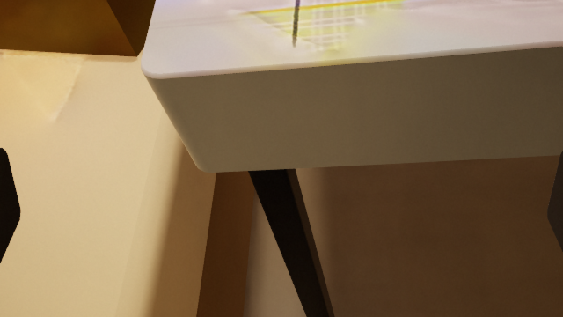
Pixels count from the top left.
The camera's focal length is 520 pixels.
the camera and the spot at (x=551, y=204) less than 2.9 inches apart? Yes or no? no
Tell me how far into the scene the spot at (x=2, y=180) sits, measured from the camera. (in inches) 3.6 inches
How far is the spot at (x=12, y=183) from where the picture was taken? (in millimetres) 94 millimetres
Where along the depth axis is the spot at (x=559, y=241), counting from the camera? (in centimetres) 9.3 centimetres
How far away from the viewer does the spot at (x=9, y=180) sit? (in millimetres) 93 millimetres
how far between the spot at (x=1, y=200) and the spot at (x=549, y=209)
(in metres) 0.099 metres
